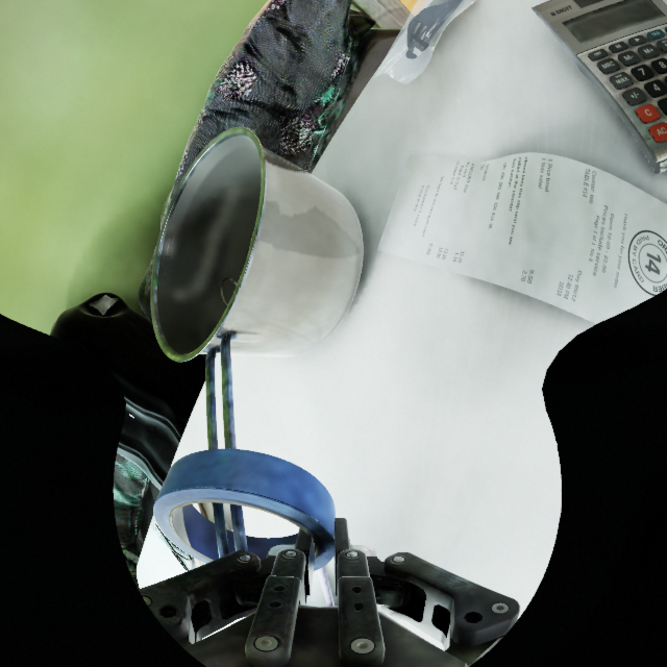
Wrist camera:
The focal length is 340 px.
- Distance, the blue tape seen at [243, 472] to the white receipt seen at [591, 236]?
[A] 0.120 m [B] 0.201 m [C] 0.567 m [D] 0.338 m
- B
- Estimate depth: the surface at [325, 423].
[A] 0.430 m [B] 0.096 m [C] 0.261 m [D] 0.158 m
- C
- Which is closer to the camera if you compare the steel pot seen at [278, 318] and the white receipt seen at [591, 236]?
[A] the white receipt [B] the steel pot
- A
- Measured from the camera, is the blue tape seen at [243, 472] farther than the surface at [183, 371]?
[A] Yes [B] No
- B
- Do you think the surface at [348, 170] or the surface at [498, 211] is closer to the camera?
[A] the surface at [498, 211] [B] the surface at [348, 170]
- A
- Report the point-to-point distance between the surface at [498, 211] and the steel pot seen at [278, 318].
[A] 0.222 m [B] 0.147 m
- B
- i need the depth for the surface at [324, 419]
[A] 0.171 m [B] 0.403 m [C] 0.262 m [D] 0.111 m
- C
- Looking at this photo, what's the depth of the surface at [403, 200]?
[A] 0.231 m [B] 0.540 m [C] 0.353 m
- A
